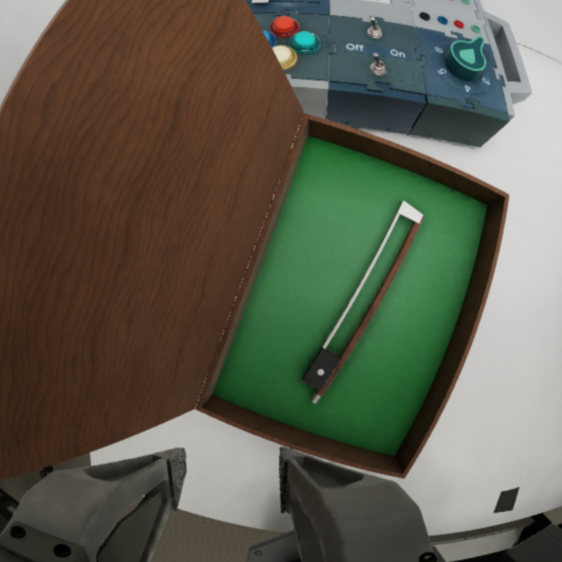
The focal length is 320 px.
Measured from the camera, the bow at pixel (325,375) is 280 millimetres away.
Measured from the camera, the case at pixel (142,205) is 132 millimetres away.
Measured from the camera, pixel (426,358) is 283 millimetres away.
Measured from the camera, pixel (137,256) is 141 millimetres away.
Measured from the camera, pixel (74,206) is 98 millimetres away.
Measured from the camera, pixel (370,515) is 53 millimetres away.
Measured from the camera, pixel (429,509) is 334 millimetres away.
